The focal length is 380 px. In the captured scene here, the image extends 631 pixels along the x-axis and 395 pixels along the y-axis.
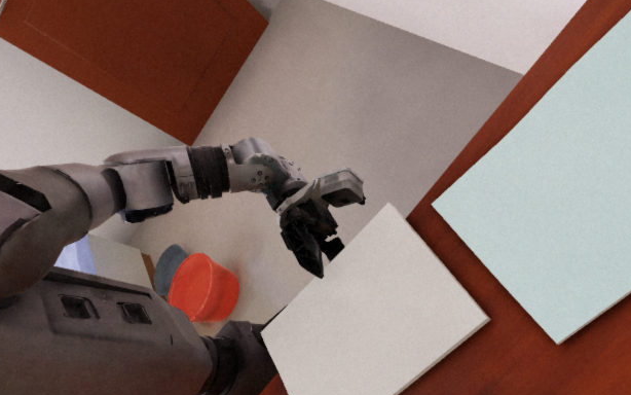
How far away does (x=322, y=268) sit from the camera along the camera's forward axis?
1.355 ft

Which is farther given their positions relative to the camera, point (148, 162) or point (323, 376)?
point (148, 162)

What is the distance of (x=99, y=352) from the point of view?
0.34 metres

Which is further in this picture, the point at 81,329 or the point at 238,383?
the point at 238,383

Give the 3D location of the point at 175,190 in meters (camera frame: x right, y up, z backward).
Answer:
(-0.155, -0.007, -0.478)

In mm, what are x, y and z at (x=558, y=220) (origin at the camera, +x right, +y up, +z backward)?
(206, -25, -298)

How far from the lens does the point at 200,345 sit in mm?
469

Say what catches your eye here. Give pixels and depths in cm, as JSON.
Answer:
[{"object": "red round container", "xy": [203, 280], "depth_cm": 170.6}, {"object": "white rectangular slab", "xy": [395, 285], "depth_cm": 37.1}]

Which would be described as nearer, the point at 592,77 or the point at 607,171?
the point at 607,171

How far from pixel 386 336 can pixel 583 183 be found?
21.8 cm

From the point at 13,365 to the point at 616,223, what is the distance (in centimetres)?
47.1

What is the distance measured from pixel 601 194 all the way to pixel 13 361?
47.2 cm

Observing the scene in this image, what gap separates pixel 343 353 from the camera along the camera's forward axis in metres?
0.38

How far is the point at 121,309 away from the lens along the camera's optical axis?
1.321 ft

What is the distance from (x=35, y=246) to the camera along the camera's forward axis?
0.29 metres

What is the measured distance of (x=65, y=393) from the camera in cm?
31.7

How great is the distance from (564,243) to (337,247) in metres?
0.28

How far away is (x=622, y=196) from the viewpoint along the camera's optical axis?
0.908 ft
